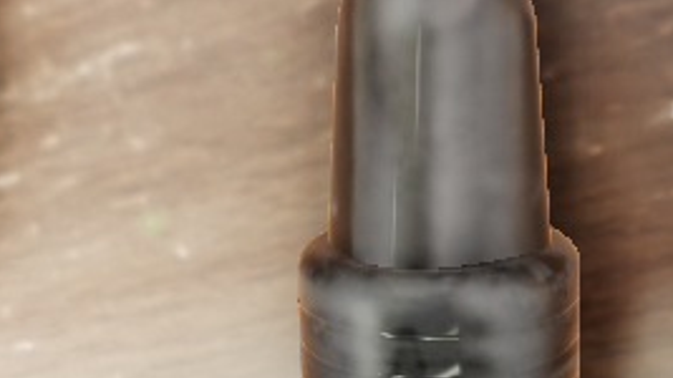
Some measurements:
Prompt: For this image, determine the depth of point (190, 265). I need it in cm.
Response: approximately 12.9cm

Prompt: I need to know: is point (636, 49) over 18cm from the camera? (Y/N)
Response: N

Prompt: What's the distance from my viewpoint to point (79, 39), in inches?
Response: approximately 4.9in

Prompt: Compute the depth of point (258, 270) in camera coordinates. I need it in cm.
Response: approximately 12.7cm

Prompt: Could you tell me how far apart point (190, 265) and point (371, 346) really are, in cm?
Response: approximately 4.7cm

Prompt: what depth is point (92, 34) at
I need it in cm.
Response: approximately 12.5cm

